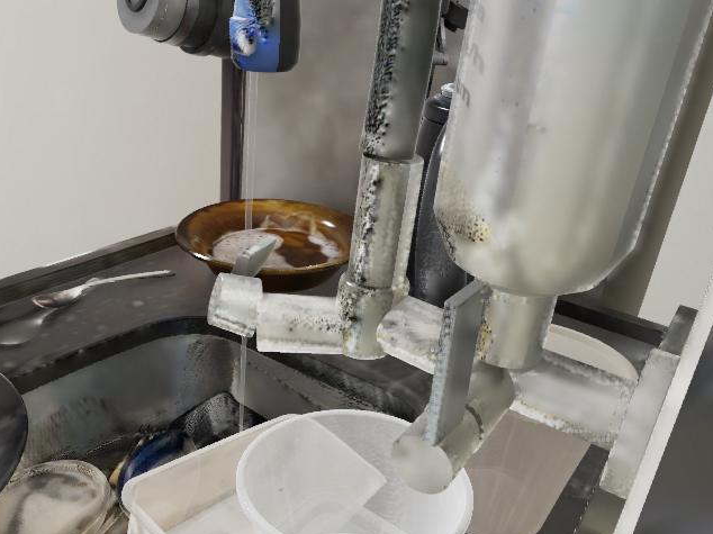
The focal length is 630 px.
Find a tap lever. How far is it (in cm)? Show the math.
Pixel: (448, 410)
Endpoints: (440, 442), (467, 285)
Size in pixels = √((467 − 440)² + (442 − 285)²) = 159 px
Actual size ≈ 4.4 cm
Distance = focal length × actual size ÷ size in pixels = 630 × 4.4 ÷ 159 = 17.4 cm
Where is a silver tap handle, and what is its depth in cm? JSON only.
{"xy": [227, 307], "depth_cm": 24.2}
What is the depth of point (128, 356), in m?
0.606
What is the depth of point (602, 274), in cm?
17.9
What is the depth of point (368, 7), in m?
0.750
